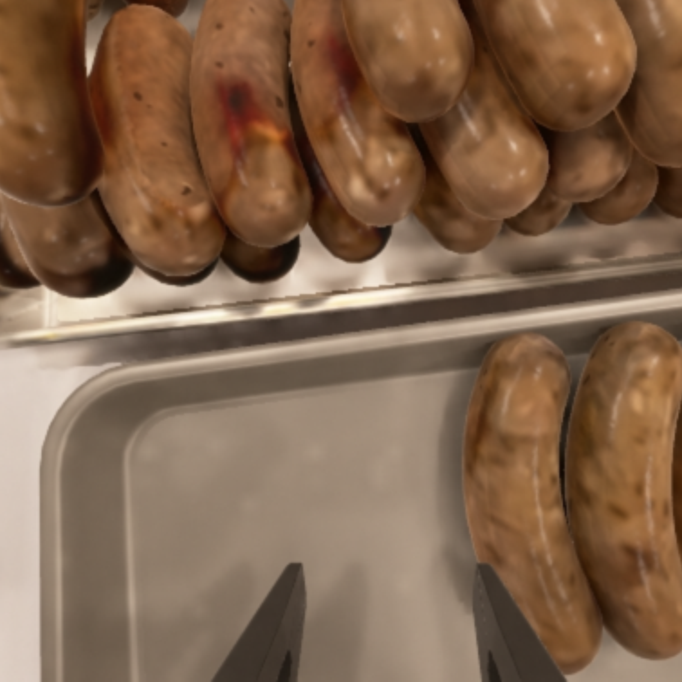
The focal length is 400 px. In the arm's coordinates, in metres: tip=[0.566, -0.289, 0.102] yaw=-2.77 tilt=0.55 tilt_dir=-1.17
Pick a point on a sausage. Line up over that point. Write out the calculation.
Sausage: at (421, 13)
Where the gripper would land: (392, 497)
Error right in the image ≈ 0.009 m
Error up in the image ≈ 0.139 m
Image right, in the arm's axes = (cos(yaw), sin(yaw)) = (cos(-2.77), sin(-2.77)) = (-0.932, -0.363)
Image up, in the arm's axes = (-sin(yaw), cos(yaw)) = (0.363, -0.932)
Move = error right × image right + error up × image up = 0.009 × (-0.932, -0.363) + 0.139 × (0.363, -0.932) = (0.042, -0.133) m
New position = tip + move = (0.566, -0.289) + (0.042, -0.133) = (0.608, -0.422) m
Distance to move = √(0.042² + (-0.133)²) = 0.139 m
Already lined up (within 0.02 m)? 0.139 ≥ 0.02, so no
